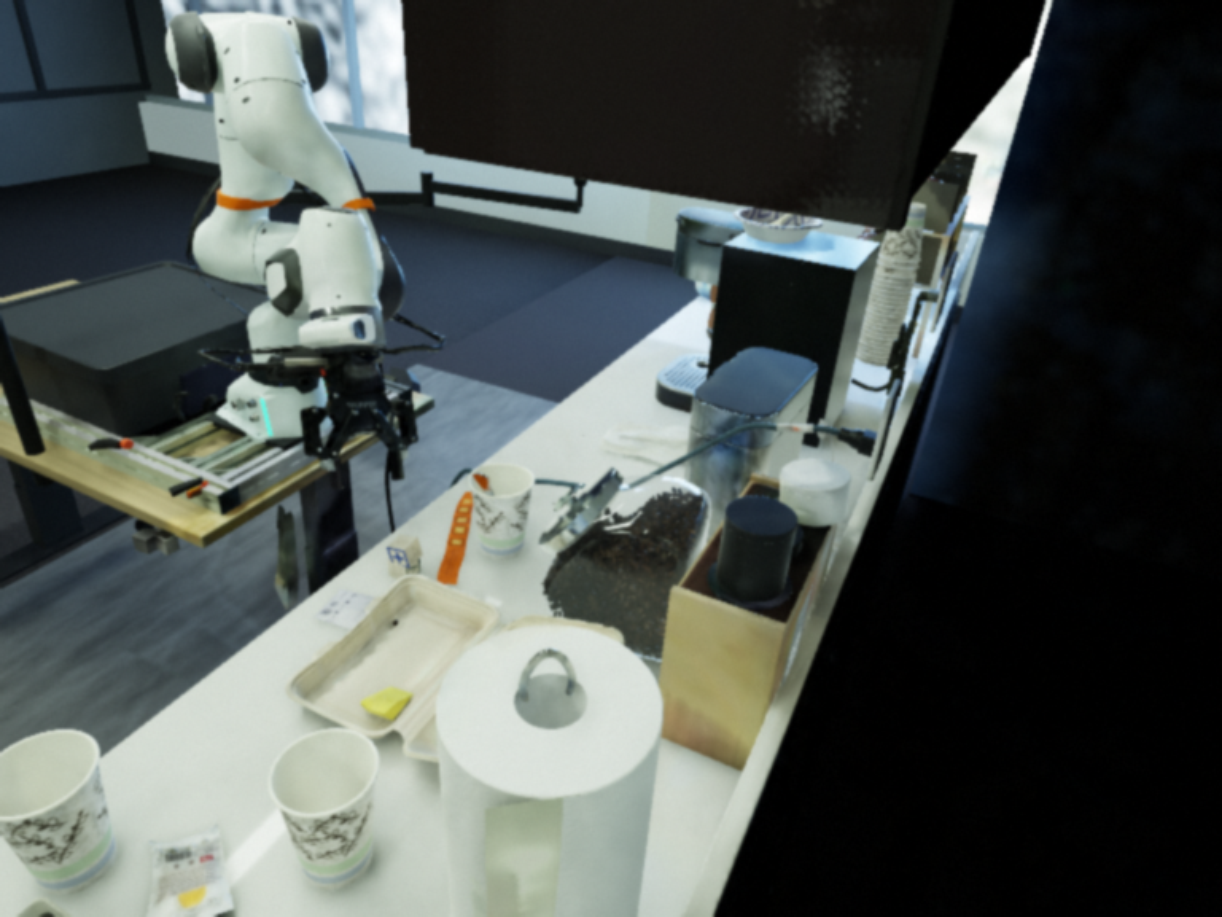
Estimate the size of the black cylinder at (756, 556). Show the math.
Real size ≈ 10.7 cm
Edges: (742, 607), (773, 500)
Apparent size = √((773 − 742)² + (607 − 500)²) = 111 px
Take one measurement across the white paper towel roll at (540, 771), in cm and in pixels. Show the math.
Real size ≈ 12.6 cm
Edges: (439, 771), (657, 771)
Apparent size = 657 − 439 = 218 px
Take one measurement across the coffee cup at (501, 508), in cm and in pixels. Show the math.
Real size ≈ 13.3 cm
Edges: (501, 463), (501, 559)
Apparent size = 559 − 463 = 96 px
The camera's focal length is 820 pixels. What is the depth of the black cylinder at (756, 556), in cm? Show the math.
Distance = focal length × real size / apparent size = 820 × 10.7 / 111 = 79.0 cm
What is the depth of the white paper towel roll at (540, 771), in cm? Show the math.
Distance = focal length × real size / apparent size = 820 × 12.6 / 218 = 47.4 cm
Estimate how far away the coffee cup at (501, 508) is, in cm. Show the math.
Distance = focal length × real size / apparent size = 820 × 13.3 / 96 = 113.6 cm
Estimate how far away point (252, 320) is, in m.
1.438
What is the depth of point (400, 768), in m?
0.829
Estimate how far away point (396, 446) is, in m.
1.057
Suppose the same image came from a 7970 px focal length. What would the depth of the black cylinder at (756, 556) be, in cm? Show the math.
Distance = focal length × real size / apparent size = 7970 × 10.7 / 111 = 768.3 cm
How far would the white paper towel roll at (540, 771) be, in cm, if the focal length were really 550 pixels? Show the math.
Distance = focal length × real size / apparent size = 550 × 12.6 / 218 = 31.8 cm
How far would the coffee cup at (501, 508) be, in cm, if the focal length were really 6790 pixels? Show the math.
Distance = focal length × real size / apparent size = 6790 × 13.3 / 96 = 940.7 cm
